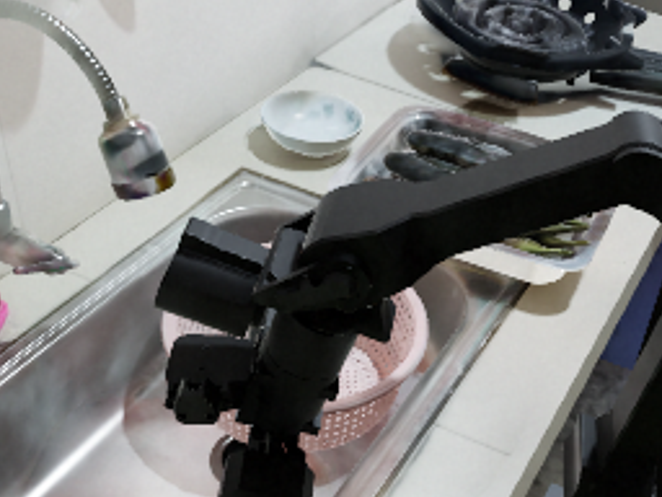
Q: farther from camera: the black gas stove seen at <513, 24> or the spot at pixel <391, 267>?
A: black gas stove seen at <513, 24>
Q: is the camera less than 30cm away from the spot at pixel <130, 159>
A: no
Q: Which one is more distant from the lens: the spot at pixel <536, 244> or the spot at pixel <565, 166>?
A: spot at pixel <536, 244>
